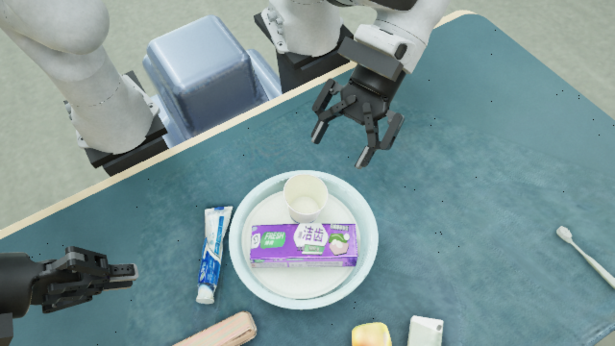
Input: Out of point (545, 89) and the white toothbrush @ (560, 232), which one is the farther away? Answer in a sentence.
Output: Comparing point (545, 89) with the white toothbrush @ (560, 232), the object at greater depth is point (545, 89).
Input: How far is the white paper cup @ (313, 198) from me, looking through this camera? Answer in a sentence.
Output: The range from the camera to the white paper cup @ (313, 198) is 829 mm.
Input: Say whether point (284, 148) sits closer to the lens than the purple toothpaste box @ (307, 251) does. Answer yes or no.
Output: no
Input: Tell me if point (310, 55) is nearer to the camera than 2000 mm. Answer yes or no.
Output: yes
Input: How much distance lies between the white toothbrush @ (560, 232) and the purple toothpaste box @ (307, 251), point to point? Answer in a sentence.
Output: From the white toothbrush @ (560, 232) to the purple toothpaste box @ (307, 251) it is 478 mm.
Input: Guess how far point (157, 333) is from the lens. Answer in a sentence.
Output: Along the camera's viewing axis, point (157, 333) is 801 mm out.
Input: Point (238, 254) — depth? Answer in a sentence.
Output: The photo places point (238, 254) at a depth of 771 mm.
